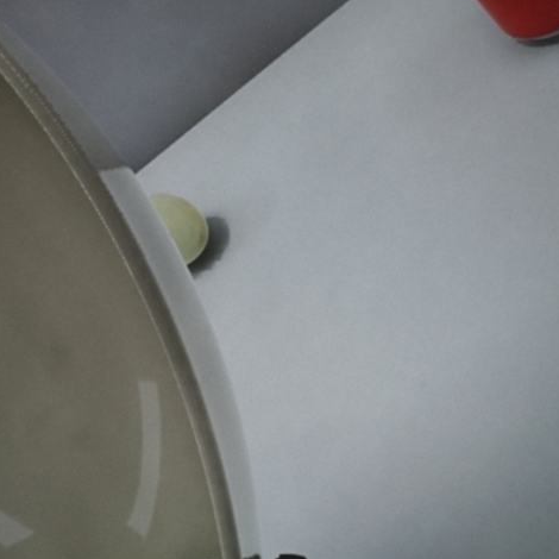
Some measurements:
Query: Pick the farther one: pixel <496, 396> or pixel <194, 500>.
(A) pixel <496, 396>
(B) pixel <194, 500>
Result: A
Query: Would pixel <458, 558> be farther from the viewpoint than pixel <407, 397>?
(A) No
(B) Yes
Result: A
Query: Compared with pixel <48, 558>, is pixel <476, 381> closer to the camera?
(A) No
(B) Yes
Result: A
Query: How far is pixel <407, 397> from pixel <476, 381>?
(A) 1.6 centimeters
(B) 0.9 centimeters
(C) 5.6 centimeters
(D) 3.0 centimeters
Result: D
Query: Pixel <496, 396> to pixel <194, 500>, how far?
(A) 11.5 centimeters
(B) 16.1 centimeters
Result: B
